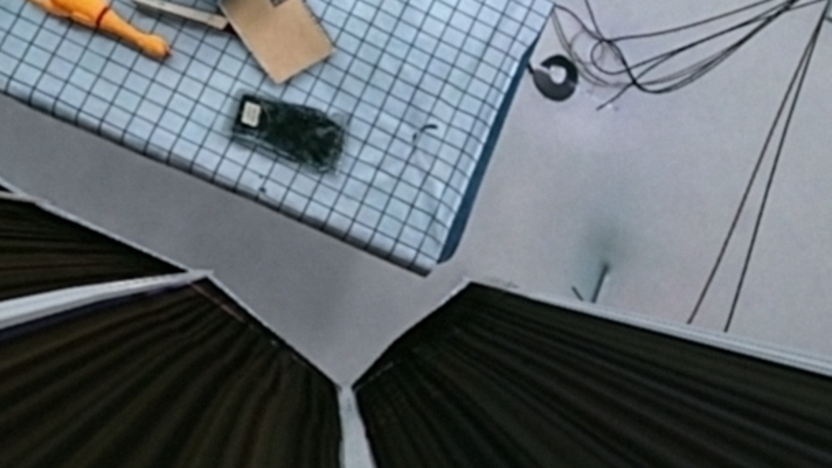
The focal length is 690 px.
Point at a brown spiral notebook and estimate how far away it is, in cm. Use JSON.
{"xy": [277, 13], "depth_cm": 139.6}
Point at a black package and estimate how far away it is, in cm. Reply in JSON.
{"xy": [307, 147], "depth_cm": 136.5}
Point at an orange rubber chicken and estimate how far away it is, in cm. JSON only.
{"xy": [97, 14], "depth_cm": 131.8}
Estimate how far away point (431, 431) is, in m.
1.007
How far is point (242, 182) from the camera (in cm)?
136.6
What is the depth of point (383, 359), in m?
1.848
